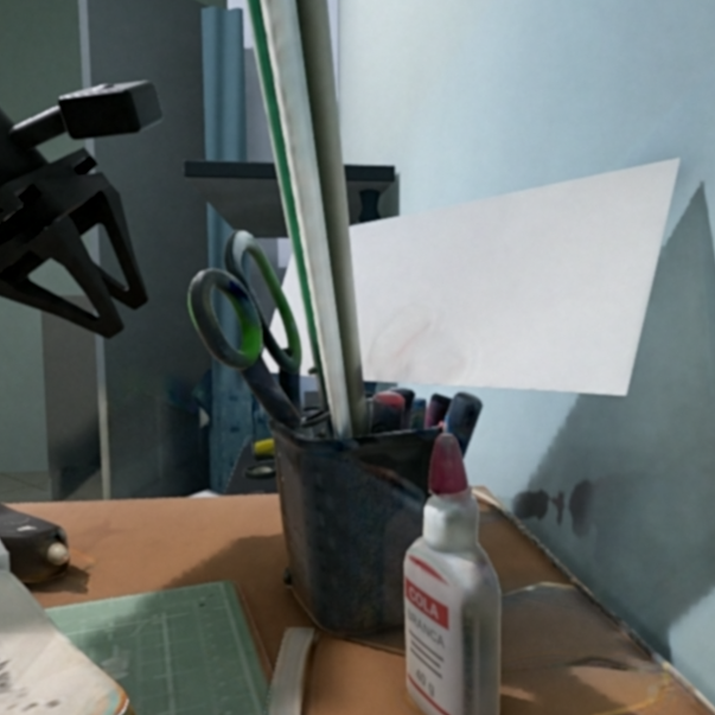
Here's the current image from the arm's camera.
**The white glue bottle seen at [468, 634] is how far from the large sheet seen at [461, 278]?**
~17.7 cm

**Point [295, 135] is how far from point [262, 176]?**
~79.6 cm

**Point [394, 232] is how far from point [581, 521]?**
~20.6 cm

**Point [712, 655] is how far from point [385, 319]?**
~22.3 cm

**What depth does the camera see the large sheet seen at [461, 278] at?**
~32.9 cm

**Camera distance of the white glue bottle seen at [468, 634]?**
~22.2 cm

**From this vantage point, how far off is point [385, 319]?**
~36.8 cm

